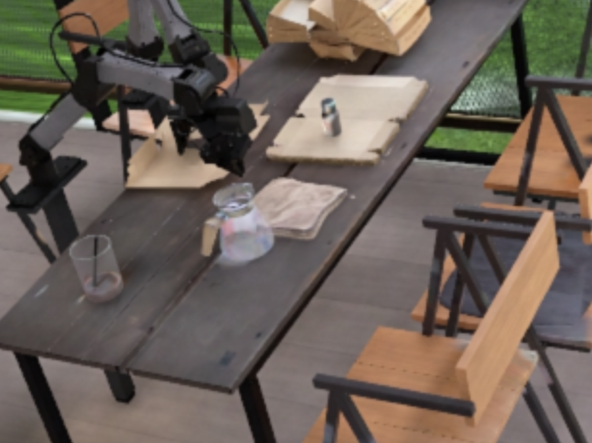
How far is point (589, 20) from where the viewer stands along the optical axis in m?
3.286

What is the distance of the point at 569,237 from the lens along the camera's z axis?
9.663 feet

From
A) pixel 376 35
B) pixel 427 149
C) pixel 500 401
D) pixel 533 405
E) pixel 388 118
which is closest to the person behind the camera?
pixel 500 401

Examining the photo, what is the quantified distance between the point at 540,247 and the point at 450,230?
0.237 metres

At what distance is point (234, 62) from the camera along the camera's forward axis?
157.28 inches

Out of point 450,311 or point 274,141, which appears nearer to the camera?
point 450,311

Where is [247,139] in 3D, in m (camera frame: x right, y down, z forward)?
(-0.102, -0.174, 2.787)

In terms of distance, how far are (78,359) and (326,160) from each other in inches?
29.04

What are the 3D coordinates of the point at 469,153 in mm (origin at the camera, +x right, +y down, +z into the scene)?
(507, -200, 3809)

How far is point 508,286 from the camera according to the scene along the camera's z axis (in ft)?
7.342

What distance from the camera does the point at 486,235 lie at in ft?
8.493

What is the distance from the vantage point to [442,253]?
2.582 m

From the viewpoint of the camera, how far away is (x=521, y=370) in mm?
2592

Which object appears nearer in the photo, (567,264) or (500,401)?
(500,401)

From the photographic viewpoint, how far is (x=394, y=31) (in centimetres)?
319.6

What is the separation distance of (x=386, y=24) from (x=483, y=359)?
1.250 metres

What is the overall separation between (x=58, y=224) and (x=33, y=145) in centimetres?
23.1
